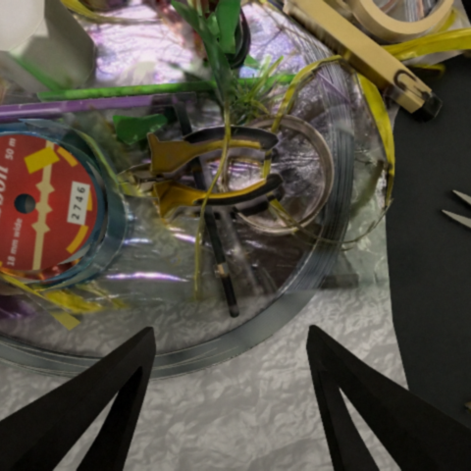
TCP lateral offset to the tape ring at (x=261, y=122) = 0.9 inches right.
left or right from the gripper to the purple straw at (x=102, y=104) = Left.
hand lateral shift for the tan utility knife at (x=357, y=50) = 3.6 inches right.
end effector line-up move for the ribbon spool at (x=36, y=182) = 4.5 inches left and 2.3 inches up.
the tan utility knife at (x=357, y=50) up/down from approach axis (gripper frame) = 5.6 inches up.
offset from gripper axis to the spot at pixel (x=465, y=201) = 7.4 inches right and 1.4 inches up.
